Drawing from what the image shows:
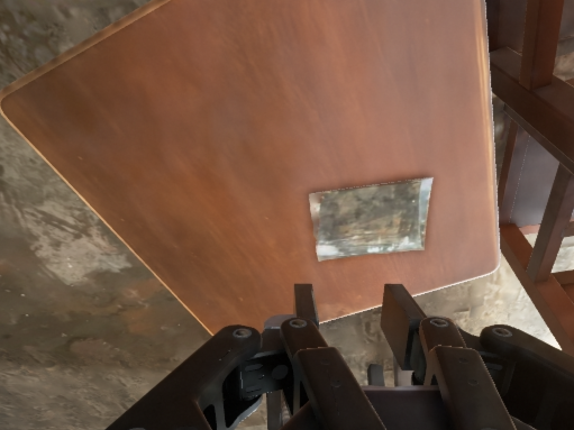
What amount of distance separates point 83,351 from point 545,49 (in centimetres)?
153.5

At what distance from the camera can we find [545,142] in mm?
695

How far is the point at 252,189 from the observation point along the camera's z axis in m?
0.408

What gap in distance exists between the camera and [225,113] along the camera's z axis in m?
0.367

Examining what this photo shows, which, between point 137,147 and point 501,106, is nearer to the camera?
point 137,147

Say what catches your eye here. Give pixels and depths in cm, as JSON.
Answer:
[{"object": "thin rectangular sheet", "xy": [342, 226], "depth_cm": 43.1}, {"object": "brown wooden stool", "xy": [129, 108], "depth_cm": 36.4}]

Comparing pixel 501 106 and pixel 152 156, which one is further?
pixel 501 106

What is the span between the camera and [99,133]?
1.232 feet

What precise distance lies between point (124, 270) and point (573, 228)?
3.590 feet

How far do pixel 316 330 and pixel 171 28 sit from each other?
29.5 cm

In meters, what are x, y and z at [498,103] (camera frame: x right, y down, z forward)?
(0.445, -0.215, 0.850)

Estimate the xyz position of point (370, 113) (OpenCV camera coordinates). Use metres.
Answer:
(0.076, -0.084, 0.368)

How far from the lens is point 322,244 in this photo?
44.5 centimetres

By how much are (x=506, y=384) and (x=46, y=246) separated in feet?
3.960

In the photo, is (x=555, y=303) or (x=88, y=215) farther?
(x=88, y=215)

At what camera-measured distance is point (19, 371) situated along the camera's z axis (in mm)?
1416

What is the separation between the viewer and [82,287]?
3.786 feet

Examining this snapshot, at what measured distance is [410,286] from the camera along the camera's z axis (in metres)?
0.487
